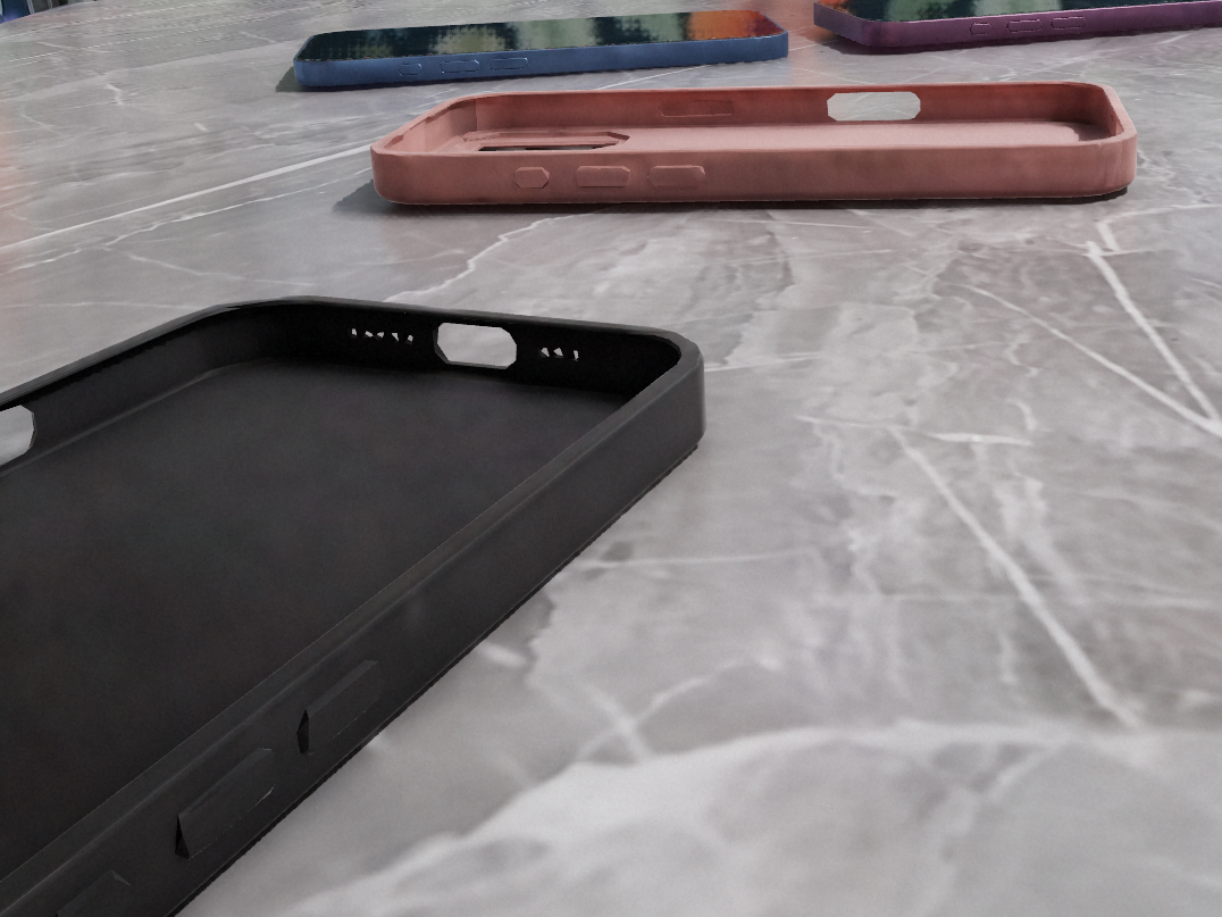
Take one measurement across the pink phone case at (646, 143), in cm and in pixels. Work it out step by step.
True size ≈ 15.4 cm
Opposite edges: (370, 147), (1137, 137)
Size in the image = √((1137 - 370)² + (147 - 137)²) = 767 px
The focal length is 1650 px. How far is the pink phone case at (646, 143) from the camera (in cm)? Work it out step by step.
Depth = focal length · true size / size in the image = 1650 · 15.4 / 767 = 33.1 cm
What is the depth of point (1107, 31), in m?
0.509
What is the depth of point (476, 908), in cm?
11.6
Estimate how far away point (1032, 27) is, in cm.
50.2
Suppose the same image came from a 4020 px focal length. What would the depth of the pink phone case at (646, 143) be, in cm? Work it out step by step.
Depth = focal length · true size / size in the image = 4020 · 15.4 / 767 = 80.7 cm
